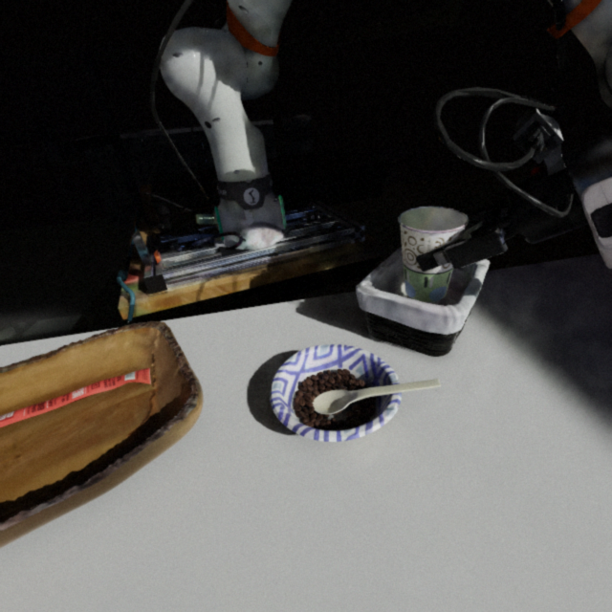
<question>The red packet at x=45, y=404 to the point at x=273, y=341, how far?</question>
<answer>11.7 in</answer>
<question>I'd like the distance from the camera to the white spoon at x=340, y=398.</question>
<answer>15.9 in</answer>
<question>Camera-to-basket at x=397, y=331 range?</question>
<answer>18.9 in</answer>
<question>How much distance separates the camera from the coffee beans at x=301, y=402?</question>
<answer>15.8 in</answer>
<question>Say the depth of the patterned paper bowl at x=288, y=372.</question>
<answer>16.6 in</answer>
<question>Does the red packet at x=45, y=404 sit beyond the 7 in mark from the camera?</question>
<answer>yes</answer>
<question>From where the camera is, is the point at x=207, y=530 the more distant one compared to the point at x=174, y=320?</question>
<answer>no</answer>
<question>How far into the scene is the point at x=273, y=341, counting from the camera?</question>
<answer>20.9 in</answer>
